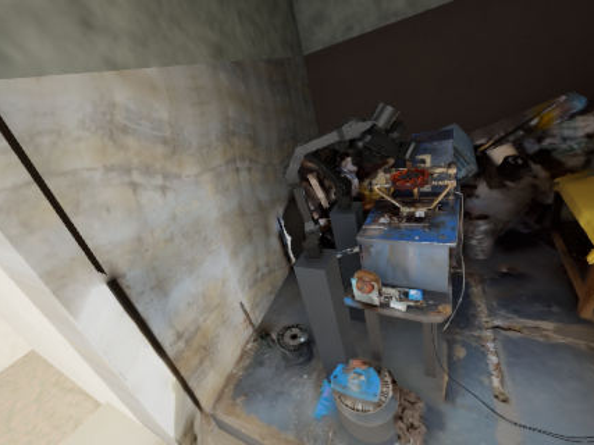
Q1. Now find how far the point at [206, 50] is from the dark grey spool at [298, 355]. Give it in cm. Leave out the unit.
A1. 188

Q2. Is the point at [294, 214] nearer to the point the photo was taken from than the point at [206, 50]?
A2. no

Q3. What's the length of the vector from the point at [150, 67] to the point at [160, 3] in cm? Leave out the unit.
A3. 35

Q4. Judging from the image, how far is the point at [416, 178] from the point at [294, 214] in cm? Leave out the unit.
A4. 131

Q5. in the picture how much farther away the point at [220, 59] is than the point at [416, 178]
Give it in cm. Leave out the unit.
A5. 66

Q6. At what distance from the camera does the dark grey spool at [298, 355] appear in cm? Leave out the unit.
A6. 159

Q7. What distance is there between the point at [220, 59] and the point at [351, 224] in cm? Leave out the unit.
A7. 130

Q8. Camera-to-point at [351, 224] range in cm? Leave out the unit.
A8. 144

